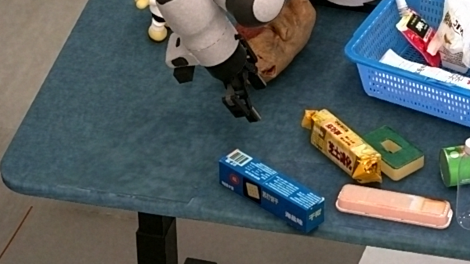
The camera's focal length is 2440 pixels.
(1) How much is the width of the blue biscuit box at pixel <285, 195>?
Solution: 0.07 m
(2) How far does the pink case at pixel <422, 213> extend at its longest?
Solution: 0.20 m
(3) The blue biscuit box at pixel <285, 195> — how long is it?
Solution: 0.22 m
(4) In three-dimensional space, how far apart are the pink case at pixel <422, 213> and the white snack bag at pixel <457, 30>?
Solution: 0.45 m
